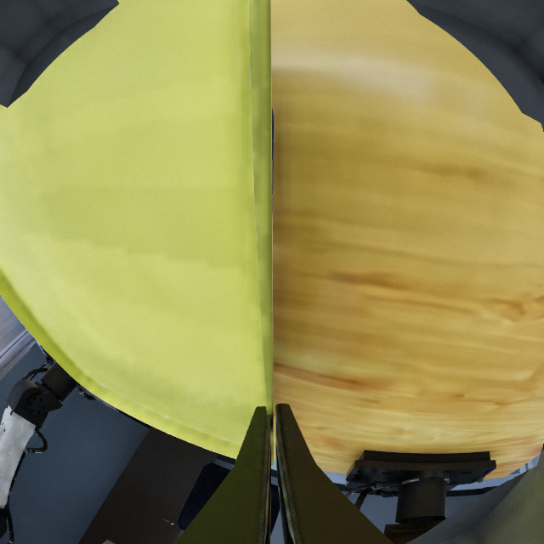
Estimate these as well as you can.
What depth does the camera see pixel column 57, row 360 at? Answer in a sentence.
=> From where the picture was taken, pixel column 57, row 360 is about 7.5in away.
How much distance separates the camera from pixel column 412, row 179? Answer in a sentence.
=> From the lens, pixel column 412, row 179 is about 4.7in away.
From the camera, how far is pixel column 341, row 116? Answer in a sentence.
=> From the look of it, pixel column 341, row 116 is 4.5in from the camera.
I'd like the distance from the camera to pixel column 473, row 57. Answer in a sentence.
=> The range from the camera to pixel column 473, row 57 is 2.9in.
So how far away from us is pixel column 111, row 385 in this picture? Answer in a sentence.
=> The depth of pixel column 111, row 385 is 7.9in.
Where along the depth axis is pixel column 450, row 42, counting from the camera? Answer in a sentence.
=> The camera's distance to pixel column 450, row 42 comes out to 3.0in.
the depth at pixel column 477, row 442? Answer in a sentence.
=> The z-distance from the camera to pixel column 477, row 442 is 8.3in.
